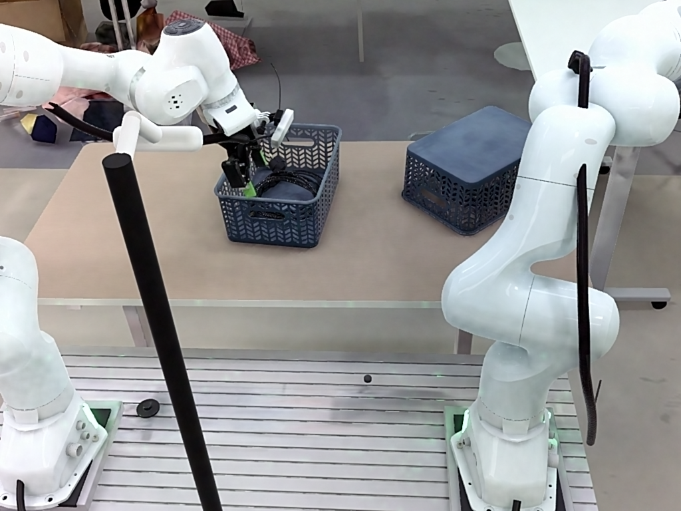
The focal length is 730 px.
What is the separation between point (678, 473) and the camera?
211.6 cm

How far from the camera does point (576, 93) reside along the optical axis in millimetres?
1071

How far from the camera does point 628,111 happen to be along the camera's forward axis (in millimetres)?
1018

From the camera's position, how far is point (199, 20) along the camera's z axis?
1.201m

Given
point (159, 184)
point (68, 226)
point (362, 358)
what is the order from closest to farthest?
point (362, 358) < point (68, 226) < point (159, 184)

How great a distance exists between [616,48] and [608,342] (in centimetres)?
43.5

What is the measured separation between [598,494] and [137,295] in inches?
56.23

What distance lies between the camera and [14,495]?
1.245m

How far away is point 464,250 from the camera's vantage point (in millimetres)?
1523

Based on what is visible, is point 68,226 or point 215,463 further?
point 68,226

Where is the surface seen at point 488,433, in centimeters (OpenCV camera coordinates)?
(24.4, 29.3, 120.0)

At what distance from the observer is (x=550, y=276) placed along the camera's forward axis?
1.451 meters

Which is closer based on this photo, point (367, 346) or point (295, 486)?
point (295, 486)

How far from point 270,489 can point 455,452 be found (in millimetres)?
331

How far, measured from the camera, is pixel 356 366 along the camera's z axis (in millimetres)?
1486

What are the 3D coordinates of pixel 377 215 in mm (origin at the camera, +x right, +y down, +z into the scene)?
(83, -90, 1630)

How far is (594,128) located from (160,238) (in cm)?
95.8
